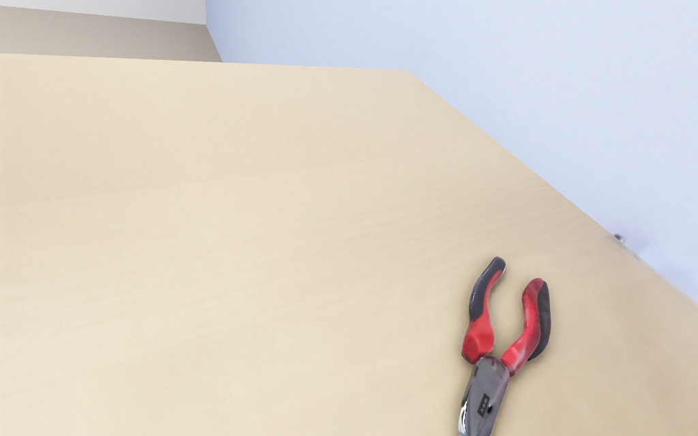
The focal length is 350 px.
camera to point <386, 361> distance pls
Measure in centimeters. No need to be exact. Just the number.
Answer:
21
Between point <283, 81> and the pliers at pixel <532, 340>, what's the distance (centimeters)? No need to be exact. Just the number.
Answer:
43
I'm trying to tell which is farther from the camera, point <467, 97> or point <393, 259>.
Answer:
point <467, 97>
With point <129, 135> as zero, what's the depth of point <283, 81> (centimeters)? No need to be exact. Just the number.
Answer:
17
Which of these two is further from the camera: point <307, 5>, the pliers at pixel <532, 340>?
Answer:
point <307, 5>
